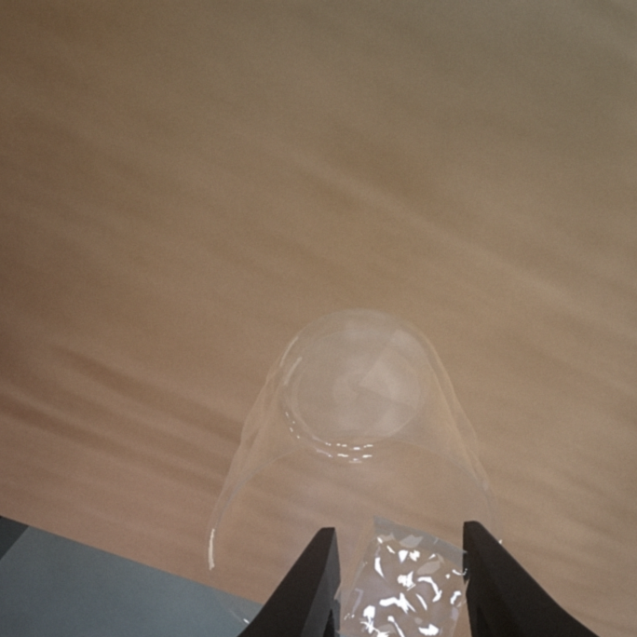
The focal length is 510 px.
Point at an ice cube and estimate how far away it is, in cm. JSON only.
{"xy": [413, 619], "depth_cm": 9.0}
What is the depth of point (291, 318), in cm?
18.6
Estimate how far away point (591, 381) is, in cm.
19.8
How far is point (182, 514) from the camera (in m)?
0.22
